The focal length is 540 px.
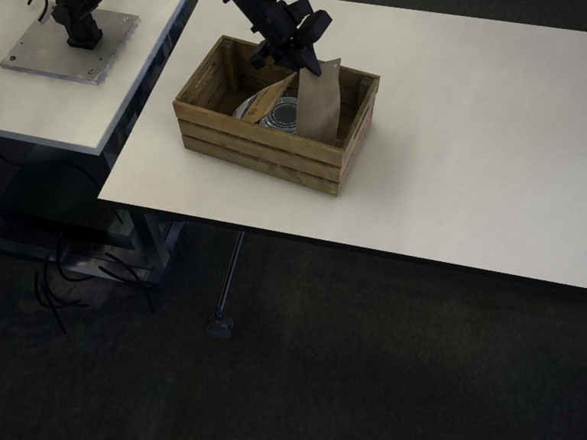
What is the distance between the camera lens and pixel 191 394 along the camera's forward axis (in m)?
1.607

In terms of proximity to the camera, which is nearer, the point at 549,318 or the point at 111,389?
the point at 111,389

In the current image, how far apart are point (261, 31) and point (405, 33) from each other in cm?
56.4

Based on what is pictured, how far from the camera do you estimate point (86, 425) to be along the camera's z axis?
1560mm

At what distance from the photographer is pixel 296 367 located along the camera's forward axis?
1.649 metres

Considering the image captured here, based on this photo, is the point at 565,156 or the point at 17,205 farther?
the point at 17,205

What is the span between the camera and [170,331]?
5.626 ft

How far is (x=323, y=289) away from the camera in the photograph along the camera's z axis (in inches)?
70.59

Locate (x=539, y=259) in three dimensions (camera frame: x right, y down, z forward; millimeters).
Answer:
(460, 74, 1017)

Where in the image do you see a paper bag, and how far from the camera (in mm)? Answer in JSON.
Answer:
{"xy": [248, 111], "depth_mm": 1089}

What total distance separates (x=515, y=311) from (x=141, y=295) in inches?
47.82

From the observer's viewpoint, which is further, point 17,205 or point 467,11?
point 467,11

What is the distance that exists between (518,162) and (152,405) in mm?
1196

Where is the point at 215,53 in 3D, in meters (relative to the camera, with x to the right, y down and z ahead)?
(-0.164, -0.353, 1.146)

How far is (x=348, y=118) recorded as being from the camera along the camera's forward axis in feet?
3.952

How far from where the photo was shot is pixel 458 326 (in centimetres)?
171.8

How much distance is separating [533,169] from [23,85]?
1.150m

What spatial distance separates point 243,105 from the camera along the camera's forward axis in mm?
1162
